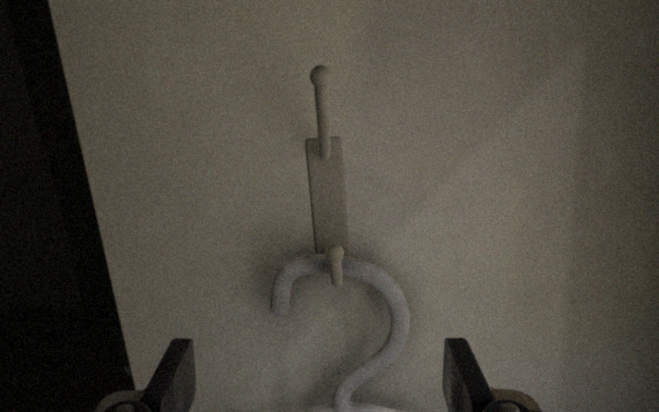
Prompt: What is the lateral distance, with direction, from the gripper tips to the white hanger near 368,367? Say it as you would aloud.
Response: twenty-three millimetres right

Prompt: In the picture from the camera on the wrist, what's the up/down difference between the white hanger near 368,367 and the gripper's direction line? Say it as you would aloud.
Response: fifty-one millimetres down

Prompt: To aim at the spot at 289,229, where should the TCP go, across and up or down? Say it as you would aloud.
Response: seventeen millimetres left; fifteen millimetres up

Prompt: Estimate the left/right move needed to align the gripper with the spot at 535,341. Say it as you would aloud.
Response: one hundred seventeen millimetres right

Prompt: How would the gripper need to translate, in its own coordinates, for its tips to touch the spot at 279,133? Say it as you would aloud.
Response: twenty-one millimetres left; sixty-four millimetres up; eighty-four millimetres forward

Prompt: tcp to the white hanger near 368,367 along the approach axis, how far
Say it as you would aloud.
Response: sixty-four millimetres

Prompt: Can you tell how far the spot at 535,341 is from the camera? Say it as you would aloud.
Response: three hundred six millimetres

